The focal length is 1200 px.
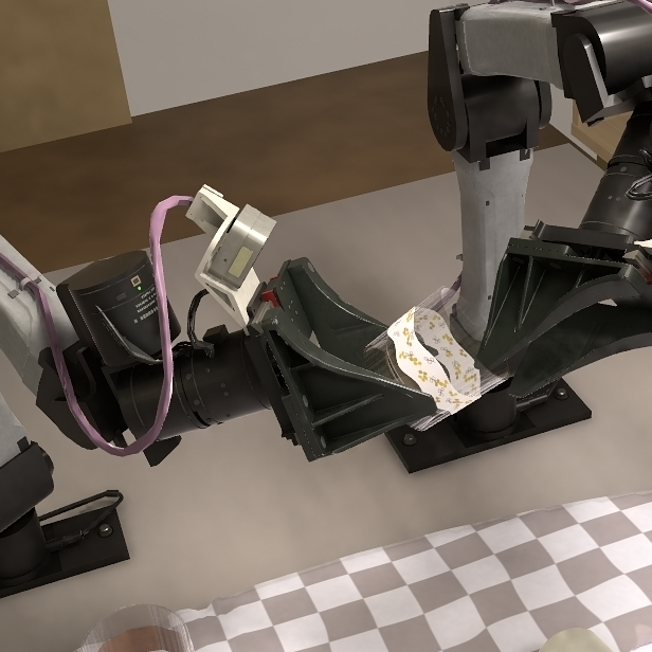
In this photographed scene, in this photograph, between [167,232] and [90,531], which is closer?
[90,531]

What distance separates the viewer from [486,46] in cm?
95.2

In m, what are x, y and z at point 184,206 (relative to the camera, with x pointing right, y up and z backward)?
(-0.319, 0.269, -2.704)

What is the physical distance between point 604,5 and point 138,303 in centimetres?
37.3

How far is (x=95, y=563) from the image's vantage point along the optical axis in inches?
45.26

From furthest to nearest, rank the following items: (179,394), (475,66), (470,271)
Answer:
1. (470,271)
2. (475,66)
3. (179,394)

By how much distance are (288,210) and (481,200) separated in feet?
5.25

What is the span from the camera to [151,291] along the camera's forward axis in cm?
78.6

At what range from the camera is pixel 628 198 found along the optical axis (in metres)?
0.76

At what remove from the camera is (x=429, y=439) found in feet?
4.10

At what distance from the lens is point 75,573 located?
1.15 m

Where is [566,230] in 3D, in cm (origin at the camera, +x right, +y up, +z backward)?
(15.4, 6.1, -76.7)

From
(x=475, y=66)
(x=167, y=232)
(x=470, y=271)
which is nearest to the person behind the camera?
(x=475, y=66)

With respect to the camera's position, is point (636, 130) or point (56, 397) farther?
point (56, 397)

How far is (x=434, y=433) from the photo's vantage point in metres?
1.26

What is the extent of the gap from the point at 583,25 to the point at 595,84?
4.1 cm

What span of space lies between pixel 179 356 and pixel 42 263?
183.0 centimetres

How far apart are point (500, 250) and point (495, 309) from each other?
0.33 metres

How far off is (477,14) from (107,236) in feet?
5.82

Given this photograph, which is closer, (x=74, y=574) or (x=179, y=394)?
(x=179, y=394)

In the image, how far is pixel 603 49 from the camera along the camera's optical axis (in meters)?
0.77

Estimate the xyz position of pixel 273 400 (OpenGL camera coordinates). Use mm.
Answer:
(-34, -48, -775)

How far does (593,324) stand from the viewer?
2.604 ft
